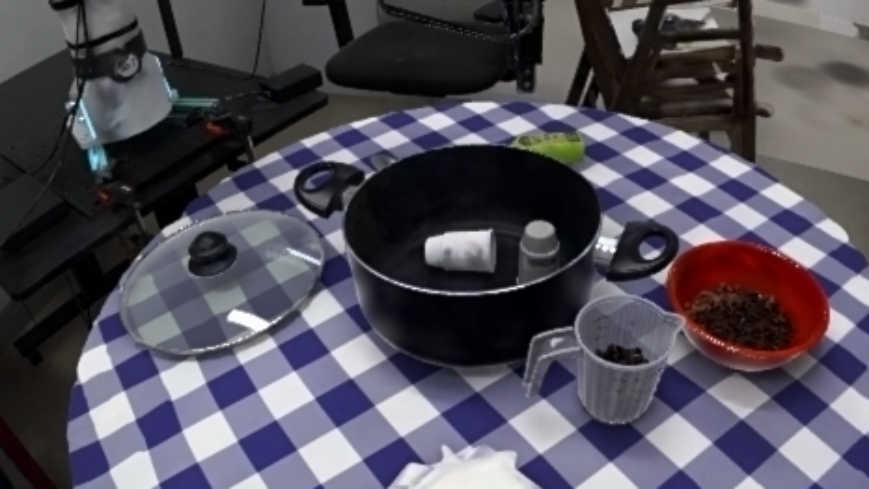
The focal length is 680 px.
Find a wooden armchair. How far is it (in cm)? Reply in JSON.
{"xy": [634, 38], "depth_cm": 181.2}
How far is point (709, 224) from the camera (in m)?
0.777
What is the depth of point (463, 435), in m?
0.580
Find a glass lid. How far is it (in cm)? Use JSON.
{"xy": [273, 265], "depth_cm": 71.3}
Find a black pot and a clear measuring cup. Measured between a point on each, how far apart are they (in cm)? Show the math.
Black pot: at (435, 310), depth ≈ 56.3 cm
Clear measuring cup: at (631, 391), depth ≈ 53.8 cm
Offset across the image ≈ 17.1 cm
Depth offset = 56.3 - 53.8 = 2.5 cm
Straight-line distance = √(offset across the image² + depth offset²) = √(17.1² + 2.5²) = 17.3 cm
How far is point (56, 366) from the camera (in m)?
1.681
